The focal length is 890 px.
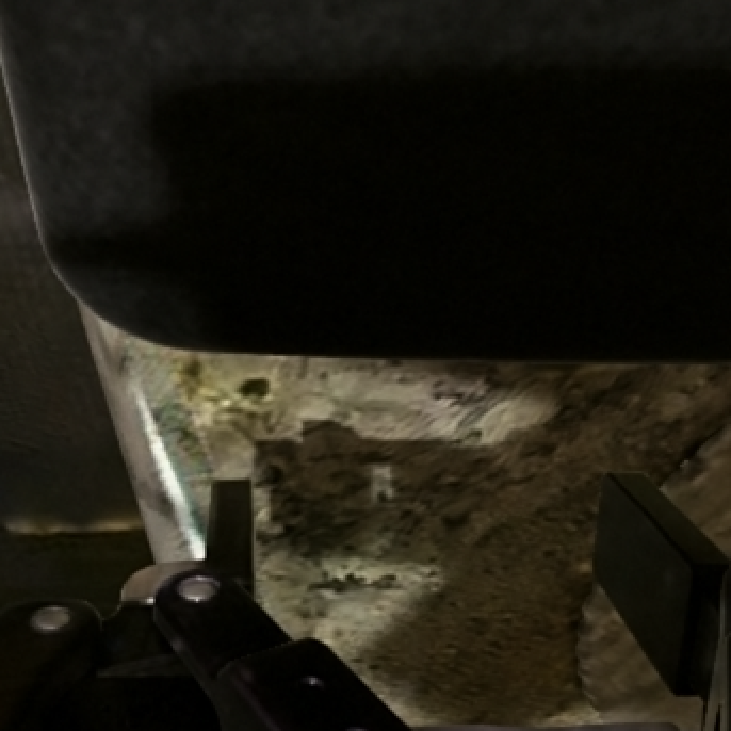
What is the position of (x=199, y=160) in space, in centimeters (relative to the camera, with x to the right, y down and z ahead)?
(-2.2, -2.6, 11.5)

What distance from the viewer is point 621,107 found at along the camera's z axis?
114mm

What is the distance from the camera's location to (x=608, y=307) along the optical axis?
0.138 m

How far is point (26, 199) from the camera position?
128.9cm

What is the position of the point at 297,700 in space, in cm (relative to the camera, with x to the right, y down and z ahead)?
(-0.7, 3.3, 8.7)

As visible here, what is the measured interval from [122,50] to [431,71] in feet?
0.119

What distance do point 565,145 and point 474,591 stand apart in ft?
0.690

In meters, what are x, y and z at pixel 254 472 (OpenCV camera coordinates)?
(-0.032, 0.030, 0.250)

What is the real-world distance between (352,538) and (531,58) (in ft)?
0.624

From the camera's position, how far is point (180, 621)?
10.7 centimetres

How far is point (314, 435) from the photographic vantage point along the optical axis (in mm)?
241

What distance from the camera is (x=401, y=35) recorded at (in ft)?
0.345

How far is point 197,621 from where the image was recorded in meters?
0.107

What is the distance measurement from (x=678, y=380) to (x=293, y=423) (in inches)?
3.86

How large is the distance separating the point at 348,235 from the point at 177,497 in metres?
0.153

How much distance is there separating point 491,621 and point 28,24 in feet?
0.856

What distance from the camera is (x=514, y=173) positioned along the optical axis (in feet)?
0.390

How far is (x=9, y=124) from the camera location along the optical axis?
3.957ft
